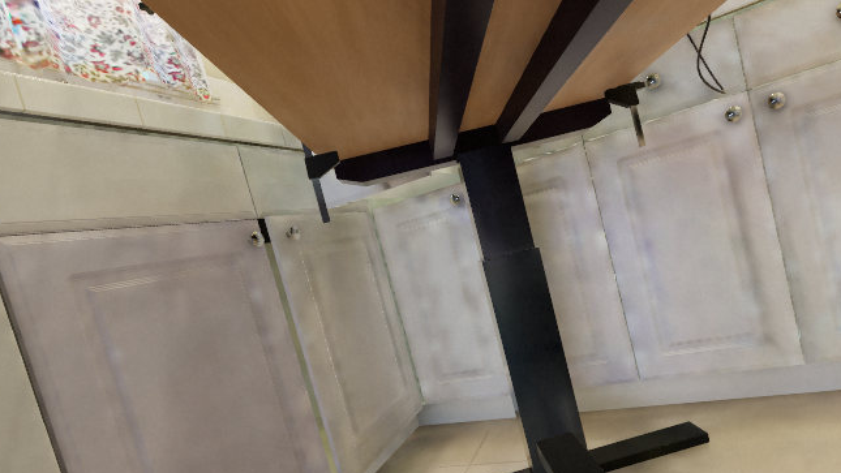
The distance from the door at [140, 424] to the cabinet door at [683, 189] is 1099 millimeters.
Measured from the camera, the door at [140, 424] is 643 millimeters away.
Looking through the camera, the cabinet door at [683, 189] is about 997 millimeters away.
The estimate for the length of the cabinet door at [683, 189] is 593 millimeters.
